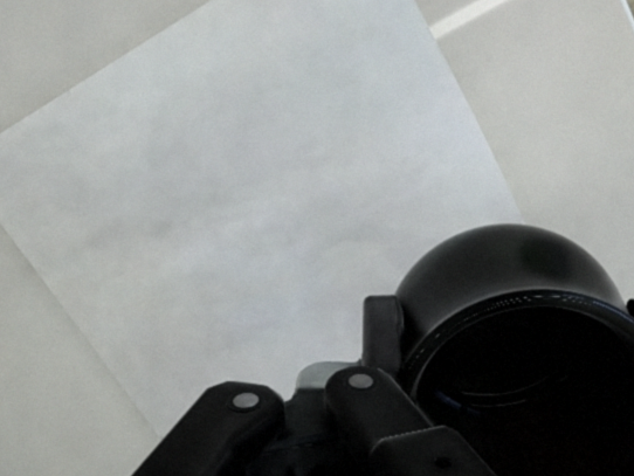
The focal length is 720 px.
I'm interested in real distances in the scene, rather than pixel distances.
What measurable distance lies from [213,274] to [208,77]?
7.6 centimetres

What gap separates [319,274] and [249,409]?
0.175 metres

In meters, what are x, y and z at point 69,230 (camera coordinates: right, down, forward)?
(-0.097, -0.003, 0.285)

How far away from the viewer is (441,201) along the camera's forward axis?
273 millimetres

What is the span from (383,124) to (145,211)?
0.097 m

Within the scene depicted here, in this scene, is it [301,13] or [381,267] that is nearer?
[301,13]

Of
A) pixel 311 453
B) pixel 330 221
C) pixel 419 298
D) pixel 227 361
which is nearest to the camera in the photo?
pixel 311 453

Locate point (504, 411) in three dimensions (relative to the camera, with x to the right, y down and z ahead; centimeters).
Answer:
(4.7, 4.3, 17.6)

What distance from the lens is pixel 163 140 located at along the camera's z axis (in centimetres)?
27.4

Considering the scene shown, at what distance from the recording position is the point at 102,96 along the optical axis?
0.270 meters

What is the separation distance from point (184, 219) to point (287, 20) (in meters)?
0.085

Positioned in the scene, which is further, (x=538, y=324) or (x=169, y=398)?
(x=169, y=398)

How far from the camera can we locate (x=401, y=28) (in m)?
0.256

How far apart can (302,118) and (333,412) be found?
0.559ft

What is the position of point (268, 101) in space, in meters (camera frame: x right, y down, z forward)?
(-0.018, -0.050, 0.266)

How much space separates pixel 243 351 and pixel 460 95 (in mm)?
133

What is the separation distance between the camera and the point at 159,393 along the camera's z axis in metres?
0.305

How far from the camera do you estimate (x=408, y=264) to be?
282mm

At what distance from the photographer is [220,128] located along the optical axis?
0.887ft

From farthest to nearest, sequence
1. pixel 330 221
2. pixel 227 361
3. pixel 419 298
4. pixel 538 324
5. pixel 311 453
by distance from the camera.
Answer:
pixel 227 361 > pixel 330 221 > pixel 538 324 > pixel 419 298 > pixel 311 453

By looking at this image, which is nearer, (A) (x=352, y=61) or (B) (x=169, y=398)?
(A) (x=352, y=61)

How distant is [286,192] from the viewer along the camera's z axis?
0.276m

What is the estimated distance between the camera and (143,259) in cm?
28.7
